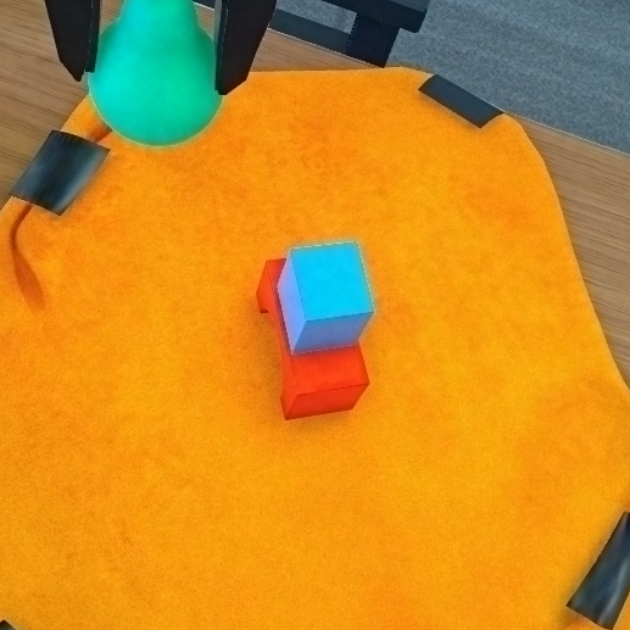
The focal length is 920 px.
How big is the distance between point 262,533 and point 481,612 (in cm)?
8.9

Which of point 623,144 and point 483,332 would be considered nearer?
point 483,332

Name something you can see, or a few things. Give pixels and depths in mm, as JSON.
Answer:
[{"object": "green pear", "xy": [146, 89], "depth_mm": 267}, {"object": "blue cube", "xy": [324, 289], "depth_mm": 329}, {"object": "red block", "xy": [307, 374], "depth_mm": 345}]

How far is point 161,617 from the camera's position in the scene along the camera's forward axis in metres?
0.326

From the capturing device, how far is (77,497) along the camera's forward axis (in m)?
0.338

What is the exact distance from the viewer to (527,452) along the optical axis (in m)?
0.381

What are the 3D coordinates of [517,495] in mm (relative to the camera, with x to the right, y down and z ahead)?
(82, 73, 372)

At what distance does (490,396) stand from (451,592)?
8.4 cm

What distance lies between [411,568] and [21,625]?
14.2 cm

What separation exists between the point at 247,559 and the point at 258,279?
0.118m

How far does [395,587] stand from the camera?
0.347 m

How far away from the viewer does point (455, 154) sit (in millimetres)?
444

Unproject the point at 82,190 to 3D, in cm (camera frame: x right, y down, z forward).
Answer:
(-9.8, -5.2, 38.7)

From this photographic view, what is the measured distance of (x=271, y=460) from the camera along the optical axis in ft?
1.177

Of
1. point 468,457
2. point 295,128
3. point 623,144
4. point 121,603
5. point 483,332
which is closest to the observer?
point 121,603

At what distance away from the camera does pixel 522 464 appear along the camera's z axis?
378 mm

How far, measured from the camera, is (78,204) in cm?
38.8

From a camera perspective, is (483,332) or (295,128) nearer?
(483,332)
